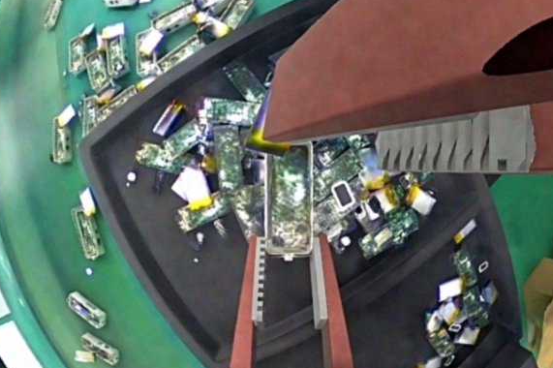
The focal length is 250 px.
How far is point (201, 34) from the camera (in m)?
0.258
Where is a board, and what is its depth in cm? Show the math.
Pixel: (220, 157)
Endpoints: (216, 126), (223, 193)
Apparent span = √((223 - 216)² + (193 - 126)²) = 67 px
Physical span ≈ 4.9 cm
Distance from the camera = focal length × physical span / apparent span = 250 × 4.9 / 67 = 18.3 cm
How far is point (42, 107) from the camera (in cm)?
25.6
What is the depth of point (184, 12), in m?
0.254
